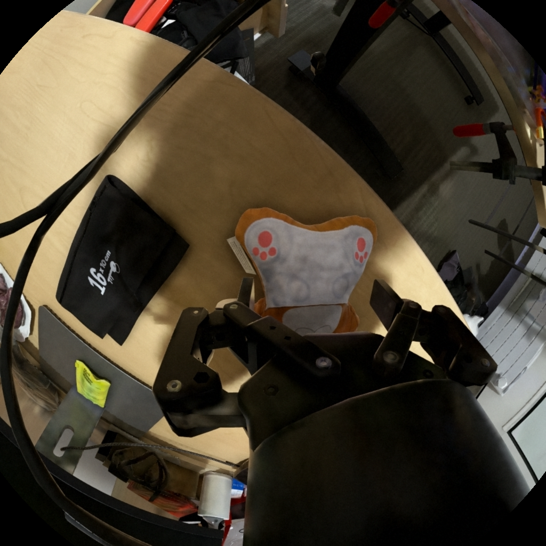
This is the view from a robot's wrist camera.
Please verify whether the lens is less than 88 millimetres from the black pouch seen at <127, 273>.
nope

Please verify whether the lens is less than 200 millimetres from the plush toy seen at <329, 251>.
yep

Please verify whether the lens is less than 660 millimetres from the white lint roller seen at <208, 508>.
yep

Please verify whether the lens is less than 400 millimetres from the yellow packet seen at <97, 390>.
yep

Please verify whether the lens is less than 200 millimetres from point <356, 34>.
nope

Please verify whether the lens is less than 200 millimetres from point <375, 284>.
yep

